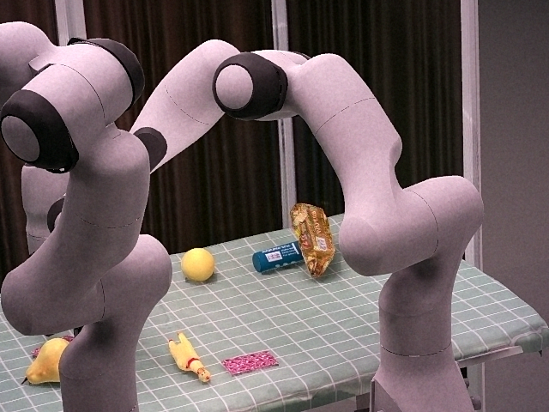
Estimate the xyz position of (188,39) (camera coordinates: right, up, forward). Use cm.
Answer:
(-16.9, 32.8, 366.0)

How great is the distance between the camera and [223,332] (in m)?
3.277

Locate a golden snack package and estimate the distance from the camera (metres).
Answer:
(314,257), 3.423 metres

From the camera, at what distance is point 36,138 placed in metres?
2.374

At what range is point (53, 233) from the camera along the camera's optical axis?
258.1 centimetres

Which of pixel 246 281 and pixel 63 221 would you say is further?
pixel 246 281

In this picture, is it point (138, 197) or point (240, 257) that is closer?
point (138, 197)

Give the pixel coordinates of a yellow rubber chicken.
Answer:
[187, 360]

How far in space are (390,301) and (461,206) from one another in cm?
17.9

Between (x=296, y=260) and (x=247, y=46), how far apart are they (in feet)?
1.646

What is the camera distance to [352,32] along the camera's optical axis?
12.092 feet

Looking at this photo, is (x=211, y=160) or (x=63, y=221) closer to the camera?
(x=63, y=221)

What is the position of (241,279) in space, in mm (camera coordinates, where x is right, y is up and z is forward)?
(-62, -137, 3472)

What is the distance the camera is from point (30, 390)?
3102 mm

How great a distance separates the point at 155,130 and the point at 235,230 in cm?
94.0

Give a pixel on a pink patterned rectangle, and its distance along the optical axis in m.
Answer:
[235,365], 3.144 m

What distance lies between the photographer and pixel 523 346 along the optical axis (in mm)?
3225

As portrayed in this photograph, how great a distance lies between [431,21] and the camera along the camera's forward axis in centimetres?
354.7

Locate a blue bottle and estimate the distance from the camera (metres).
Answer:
(263, 258), 3.474 metres

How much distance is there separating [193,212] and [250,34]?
377mm

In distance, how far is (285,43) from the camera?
149.63 inches
